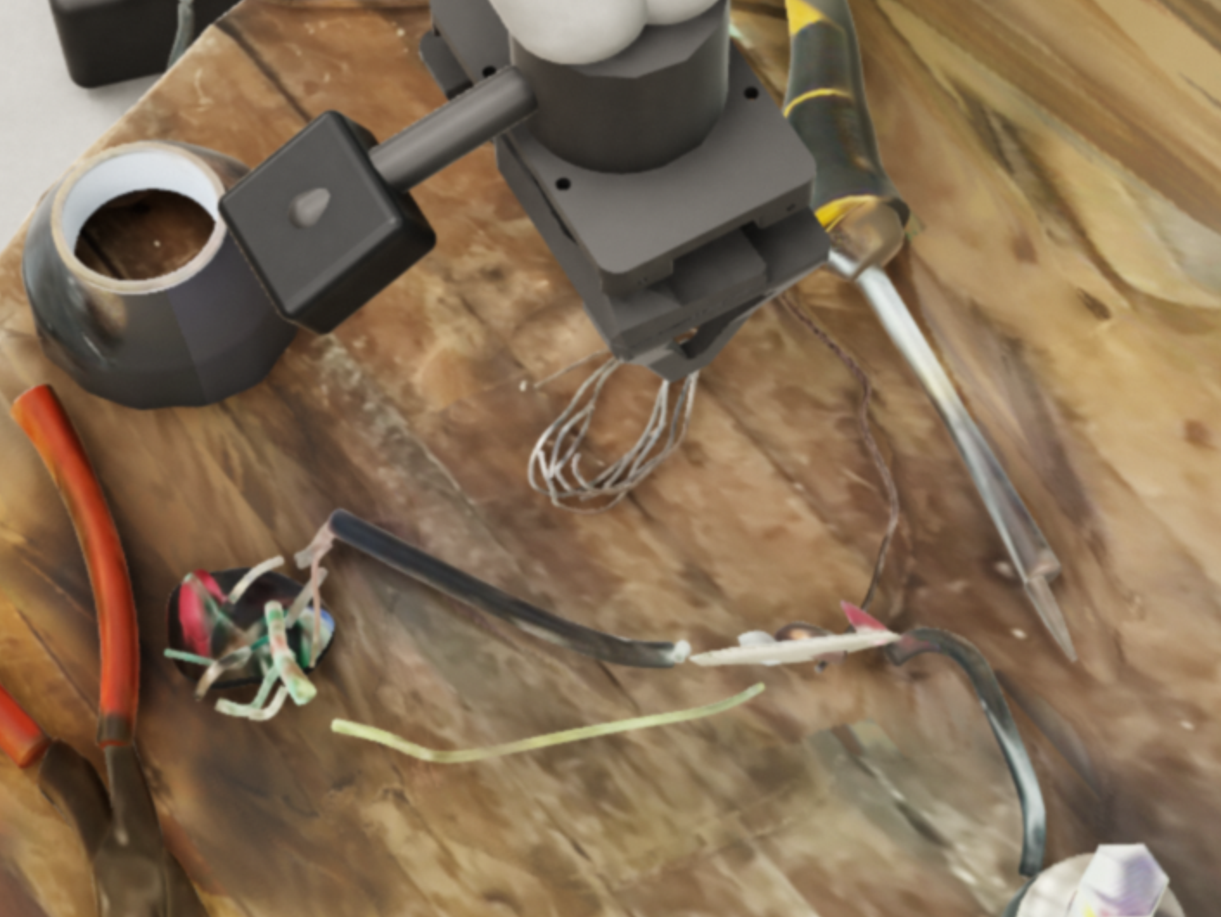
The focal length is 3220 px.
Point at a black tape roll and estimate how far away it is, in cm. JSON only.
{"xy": [232, 348], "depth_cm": 96.2}
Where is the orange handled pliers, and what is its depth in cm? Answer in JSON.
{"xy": [140, 872], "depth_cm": 90.4}
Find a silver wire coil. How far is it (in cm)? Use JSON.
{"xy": [664, 452], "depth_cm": 97.6}
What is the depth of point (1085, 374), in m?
1.00
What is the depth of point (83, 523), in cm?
94.5
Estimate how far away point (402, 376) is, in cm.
98.7
